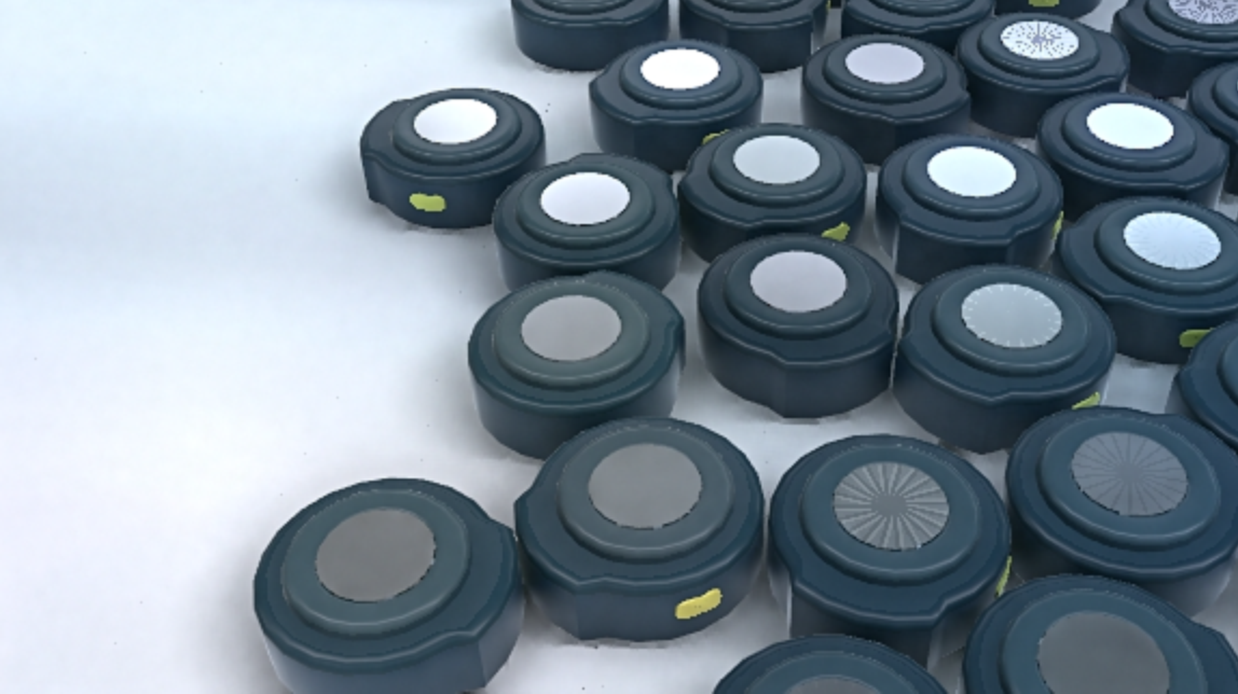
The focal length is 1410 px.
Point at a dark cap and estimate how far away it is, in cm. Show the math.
Position in the image: (555, 386)
Edge pixels: (472, 394), (683, 320)
Size in pixels = sqrt((683 - 472)^2 + (394 - 320)^2) = 224 px
Physical size: about 3.1 cm
Depth = focal length * physical size / size in pixels = 1410 * 3.1 / 224 = 19.5 cm
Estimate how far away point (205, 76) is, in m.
0.273
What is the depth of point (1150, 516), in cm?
16.8
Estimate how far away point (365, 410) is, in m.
0.201
